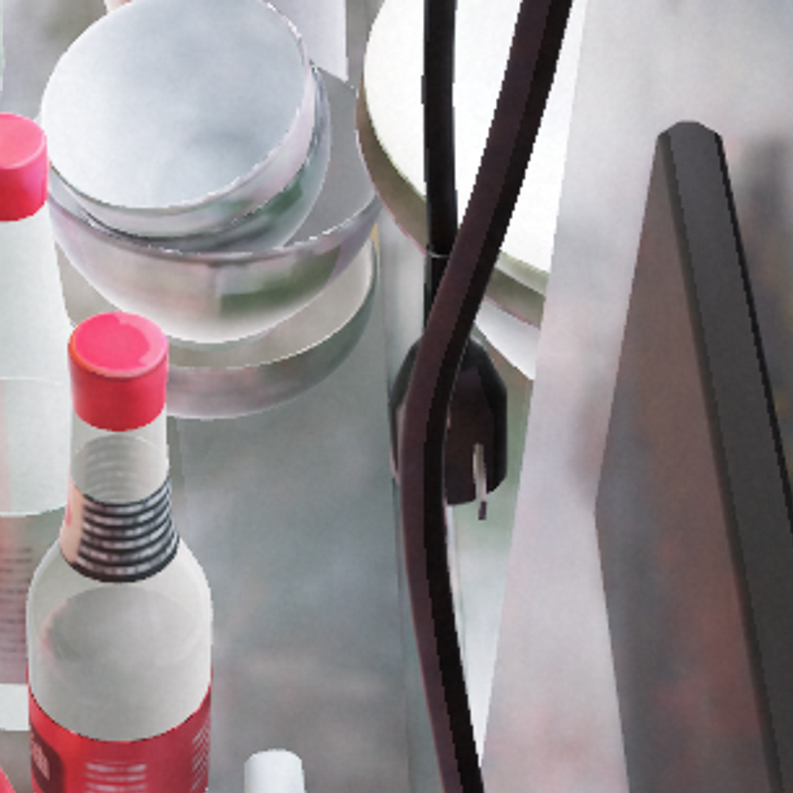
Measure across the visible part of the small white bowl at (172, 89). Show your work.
Real span: about 10.6 cm
Edge pixels: (39, 118), (314, 118)
Apparent span = 314 - 39 = 275 px
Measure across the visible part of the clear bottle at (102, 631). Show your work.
Real span: about 6.0 cm
Edge pixels: (26, 631), (210, 631)
Apparent span = 210 - 26 = 184 px
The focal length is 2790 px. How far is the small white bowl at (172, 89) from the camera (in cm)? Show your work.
Depth = focal length * real span / apparent span = 2790 * 10.6 / 275 = 107.5 cm
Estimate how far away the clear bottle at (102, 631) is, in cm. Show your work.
Depth = focal length * real span / apparent span = 2790 * 6.0 / 184 = 91.0 cm
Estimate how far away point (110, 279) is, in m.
1.045
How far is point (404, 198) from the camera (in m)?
0.823
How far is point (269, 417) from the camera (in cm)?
113.3
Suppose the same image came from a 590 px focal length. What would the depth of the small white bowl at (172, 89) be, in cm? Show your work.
Depth = focal length * real span / apparent span = 590 * 10.6 / 275 = 22.7 cm
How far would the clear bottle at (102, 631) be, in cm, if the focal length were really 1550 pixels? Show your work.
Depth = focal length * real span / apparent span = 1550 * 6.0 / 184 = 50.5 cm
